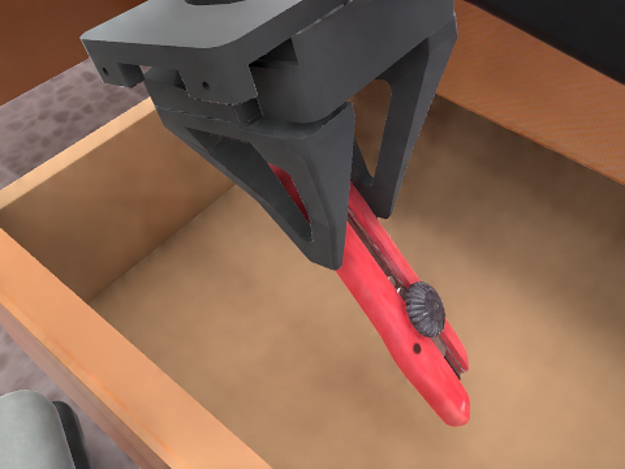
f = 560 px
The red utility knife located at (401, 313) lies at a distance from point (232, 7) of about 13 cm.
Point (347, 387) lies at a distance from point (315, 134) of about 17 cm.
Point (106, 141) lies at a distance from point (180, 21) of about 13 cm.
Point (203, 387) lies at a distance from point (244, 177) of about 13 cm.
